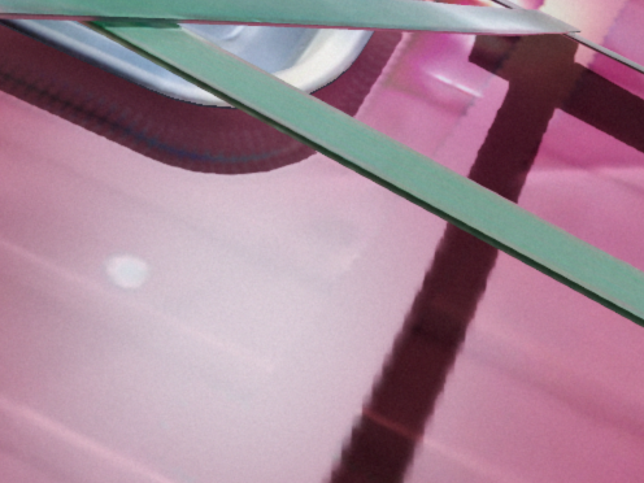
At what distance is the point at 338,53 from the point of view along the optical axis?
1.011 feet

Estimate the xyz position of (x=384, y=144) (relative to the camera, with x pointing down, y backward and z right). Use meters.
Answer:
(-0.009, -0.106, 0.006)

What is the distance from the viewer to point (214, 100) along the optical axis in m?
0.294

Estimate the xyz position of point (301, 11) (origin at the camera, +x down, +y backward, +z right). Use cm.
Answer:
(-3.2, -15.3, -0.3)

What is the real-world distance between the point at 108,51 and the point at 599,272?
0.227 m

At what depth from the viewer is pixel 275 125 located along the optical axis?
97mm

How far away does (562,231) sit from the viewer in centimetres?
10.3

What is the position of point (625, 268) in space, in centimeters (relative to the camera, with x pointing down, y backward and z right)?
(0.3, -10.1, 2.9)

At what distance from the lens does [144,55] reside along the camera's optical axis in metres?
0.101

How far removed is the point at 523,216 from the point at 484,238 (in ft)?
0.040

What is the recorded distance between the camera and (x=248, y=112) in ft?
0.322

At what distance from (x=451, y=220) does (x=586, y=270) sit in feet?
0.042

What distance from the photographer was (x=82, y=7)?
0.333ft

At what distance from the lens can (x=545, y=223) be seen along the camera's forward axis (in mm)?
104

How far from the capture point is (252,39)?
33.2cm
